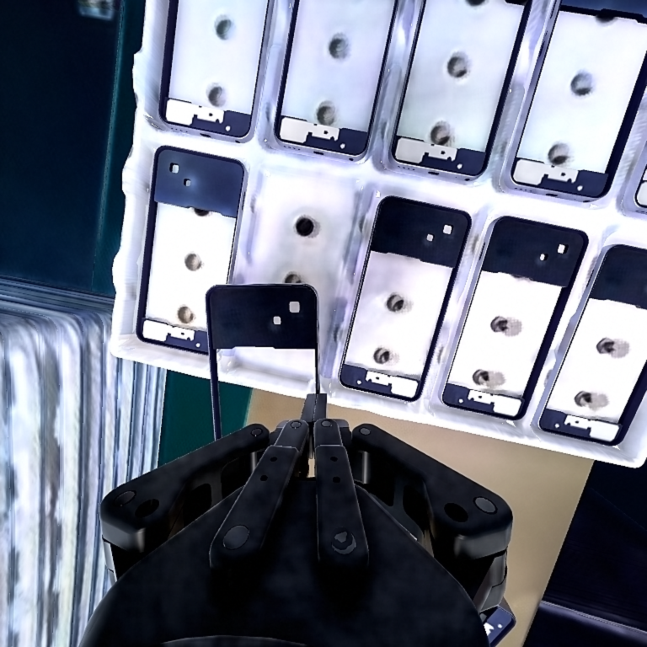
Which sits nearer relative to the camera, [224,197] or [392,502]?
[392,502]

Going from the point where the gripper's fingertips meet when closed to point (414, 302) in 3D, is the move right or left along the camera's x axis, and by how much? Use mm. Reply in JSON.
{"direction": "right", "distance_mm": 83}

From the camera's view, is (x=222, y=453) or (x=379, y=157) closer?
(x=222, y=453)

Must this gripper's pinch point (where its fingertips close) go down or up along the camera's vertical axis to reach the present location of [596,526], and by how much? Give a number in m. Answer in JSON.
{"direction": "down", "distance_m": 0.379}

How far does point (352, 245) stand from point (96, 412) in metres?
0.27

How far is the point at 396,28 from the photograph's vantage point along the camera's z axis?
170mm

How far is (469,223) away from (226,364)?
0.762 feet

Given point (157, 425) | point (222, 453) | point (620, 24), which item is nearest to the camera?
point (222, 453)

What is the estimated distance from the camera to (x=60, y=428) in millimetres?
177

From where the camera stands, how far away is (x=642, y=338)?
0.629ft

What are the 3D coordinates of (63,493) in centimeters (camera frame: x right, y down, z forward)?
(-21.6, 14.1, 18.8)

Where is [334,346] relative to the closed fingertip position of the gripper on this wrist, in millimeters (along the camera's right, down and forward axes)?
(14, -38, 38)

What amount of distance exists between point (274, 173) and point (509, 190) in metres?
0.19

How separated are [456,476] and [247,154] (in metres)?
0.24

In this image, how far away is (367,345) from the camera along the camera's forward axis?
20.2cm

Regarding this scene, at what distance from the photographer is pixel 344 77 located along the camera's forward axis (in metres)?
0.18

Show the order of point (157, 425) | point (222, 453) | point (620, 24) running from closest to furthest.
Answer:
point (222, 453), point (620, 24), point (157, 425)

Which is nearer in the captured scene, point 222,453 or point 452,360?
point 222,453

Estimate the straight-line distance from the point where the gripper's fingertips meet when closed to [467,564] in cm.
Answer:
10.6

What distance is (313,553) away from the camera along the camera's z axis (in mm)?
57

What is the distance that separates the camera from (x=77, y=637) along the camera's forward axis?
8.83 inches

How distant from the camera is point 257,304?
0.15 meters

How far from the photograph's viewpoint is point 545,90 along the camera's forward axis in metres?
0.17

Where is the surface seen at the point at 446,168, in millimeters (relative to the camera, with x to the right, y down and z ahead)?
(95, -120, 176)

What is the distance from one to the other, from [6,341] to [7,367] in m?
0.02

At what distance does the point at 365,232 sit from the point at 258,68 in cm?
14.5

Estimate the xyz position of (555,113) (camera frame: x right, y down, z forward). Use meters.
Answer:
(0.176, -0.160, 0.171)
